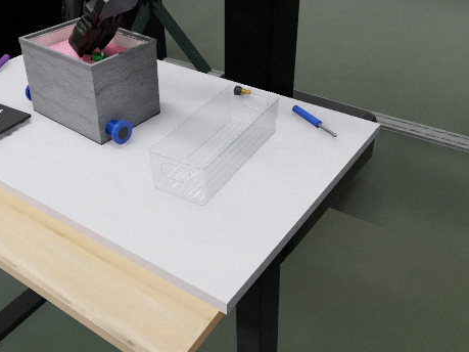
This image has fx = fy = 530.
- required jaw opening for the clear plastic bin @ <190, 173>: 118 millimeters
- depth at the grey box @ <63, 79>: 912 millimeters
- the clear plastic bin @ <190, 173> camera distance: 746 millimeters
